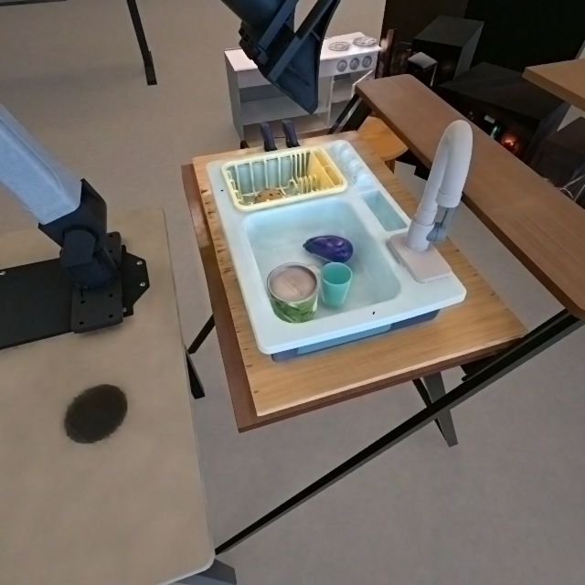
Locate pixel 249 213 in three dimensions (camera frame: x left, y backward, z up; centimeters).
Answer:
(6.3, -54.8, 11.7)

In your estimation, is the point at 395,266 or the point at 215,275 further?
the point at 215,275

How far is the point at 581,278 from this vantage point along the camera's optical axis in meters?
0.446

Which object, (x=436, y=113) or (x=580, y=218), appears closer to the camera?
(x=580, y=218)

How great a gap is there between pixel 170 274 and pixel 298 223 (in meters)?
0.225

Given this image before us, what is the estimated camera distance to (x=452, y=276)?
0.466m

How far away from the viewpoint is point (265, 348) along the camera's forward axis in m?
0.403

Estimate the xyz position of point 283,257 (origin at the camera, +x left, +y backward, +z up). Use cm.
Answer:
(1.3, -57.2, 5.4)

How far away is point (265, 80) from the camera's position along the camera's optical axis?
2048mm

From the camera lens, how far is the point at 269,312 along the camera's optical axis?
43.3cm

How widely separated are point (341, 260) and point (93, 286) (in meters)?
0.376

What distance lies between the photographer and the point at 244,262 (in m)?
0.484

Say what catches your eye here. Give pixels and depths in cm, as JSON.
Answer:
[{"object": "purple eggplant", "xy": [340, 245], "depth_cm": 53.2}, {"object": "faucet spout", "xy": [449, 164], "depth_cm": 33.1}, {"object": "teal cup", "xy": [336, 285], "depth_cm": 46.4}, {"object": "yellow dish rack", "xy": [318, 174], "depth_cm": 62.5}]

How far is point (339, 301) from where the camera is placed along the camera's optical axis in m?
0.496

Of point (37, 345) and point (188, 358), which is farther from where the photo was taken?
point (188, 358)

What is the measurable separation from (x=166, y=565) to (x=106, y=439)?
0.511ft

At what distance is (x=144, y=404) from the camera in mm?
469

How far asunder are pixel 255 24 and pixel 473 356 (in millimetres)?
476
